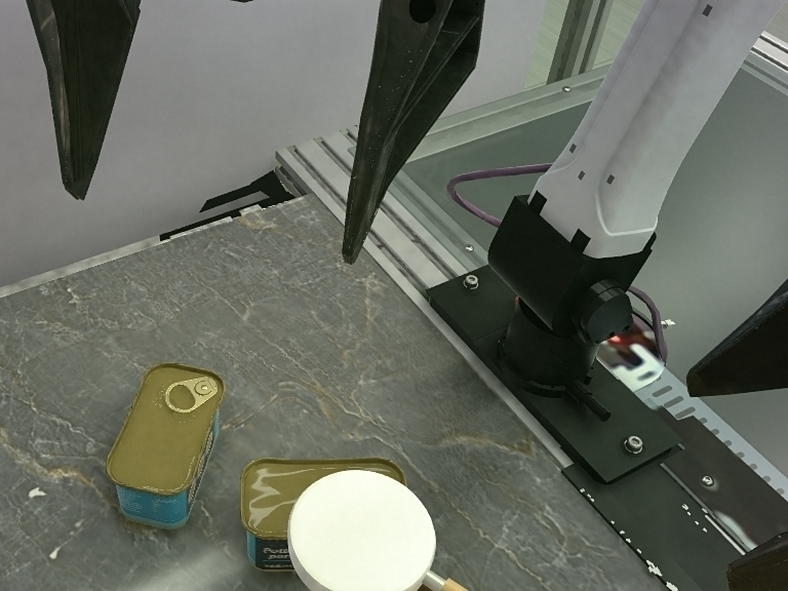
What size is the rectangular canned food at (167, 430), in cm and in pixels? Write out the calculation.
Physical size ≈ 10.6 cm
Opposite edges: (135, 522), (190, 366)
Size in the image = √((190 - 135)² + (522 - 366)²) = 165 px
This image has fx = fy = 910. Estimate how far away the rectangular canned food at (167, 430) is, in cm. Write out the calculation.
Depth = focal length · physical size / size in the image = 910 · 10.6 / 165 = 58.5 cm
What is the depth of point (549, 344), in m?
0.613
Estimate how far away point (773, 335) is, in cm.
33.2
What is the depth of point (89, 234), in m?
0.807
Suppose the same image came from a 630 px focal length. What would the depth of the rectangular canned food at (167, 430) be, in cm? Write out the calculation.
Depth = focal length · physical size / size in the image = 630 · 10.6 / 165 = 40.5 cm
